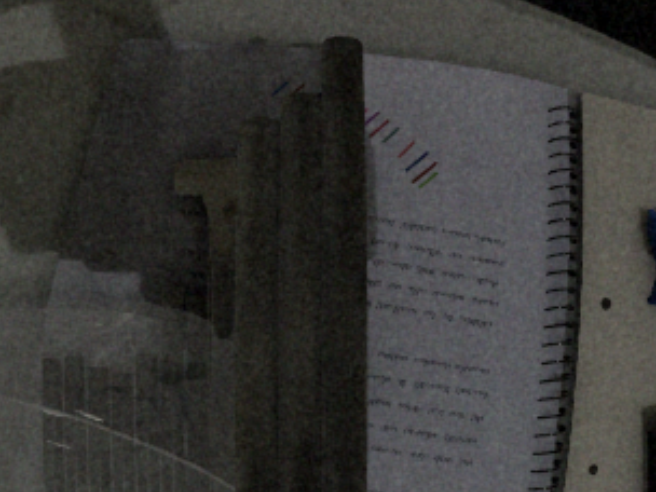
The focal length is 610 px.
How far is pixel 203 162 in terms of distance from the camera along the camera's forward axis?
263 millimetres

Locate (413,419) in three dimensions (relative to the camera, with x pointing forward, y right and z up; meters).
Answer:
(0.256, 0.037, -0.075)

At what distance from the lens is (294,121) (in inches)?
5.20

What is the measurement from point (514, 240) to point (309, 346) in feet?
0.580

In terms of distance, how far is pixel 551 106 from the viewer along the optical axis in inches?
11.33

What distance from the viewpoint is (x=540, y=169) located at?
28.1 centimetres

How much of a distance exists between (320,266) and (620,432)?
8.50 inches

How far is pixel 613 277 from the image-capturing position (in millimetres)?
280

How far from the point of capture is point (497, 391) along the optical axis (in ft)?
0.851

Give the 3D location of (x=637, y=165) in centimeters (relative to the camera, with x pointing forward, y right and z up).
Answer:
(29.2, 16.1, 4.5)

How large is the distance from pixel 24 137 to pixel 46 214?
1.85 inches

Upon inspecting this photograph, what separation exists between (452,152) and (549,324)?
0.091 metres

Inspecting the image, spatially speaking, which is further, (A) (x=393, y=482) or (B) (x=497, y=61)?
(B) (x=497, y=61)

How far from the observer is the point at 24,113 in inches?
11.65

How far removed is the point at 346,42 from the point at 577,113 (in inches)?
8.27

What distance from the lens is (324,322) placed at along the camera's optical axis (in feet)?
0.413

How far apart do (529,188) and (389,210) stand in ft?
0.225

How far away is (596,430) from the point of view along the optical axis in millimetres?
265

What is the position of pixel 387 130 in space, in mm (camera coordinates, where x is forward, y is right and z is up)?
(282, 28, 54)
